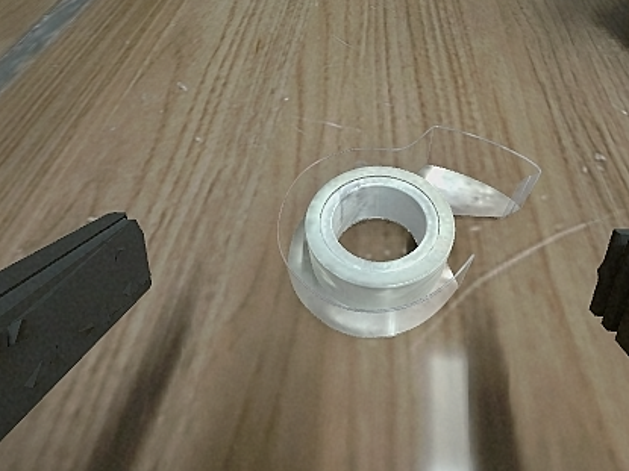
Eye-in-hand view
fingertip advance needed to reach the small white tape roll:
5.5 cm.
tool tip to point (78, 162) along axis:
8.8 cm.
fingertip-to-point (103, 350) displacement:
7.8 cm left, 4.7 cm down and 2.2 cm forward.
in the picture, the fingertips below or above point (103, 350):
Above.
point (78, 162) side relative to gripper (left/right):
Left.
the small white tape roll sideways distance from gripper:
1.0 cm right.
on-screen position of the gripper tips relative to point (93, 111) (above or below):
Below.
